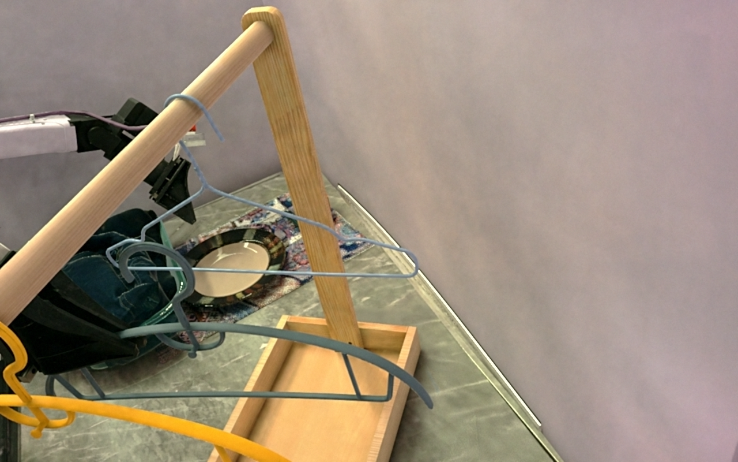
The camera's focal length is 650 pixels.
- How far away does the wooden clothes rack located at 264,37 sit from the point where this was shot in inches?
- 27.7in
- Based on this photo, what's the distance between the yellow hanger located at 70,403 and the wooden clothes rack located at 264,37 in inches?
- 16.9in
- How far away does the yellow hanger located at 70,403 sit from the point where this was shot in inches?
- 17.2in
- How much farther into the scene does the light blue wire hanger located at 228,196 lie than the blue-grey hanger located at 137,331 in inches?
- 3.5in
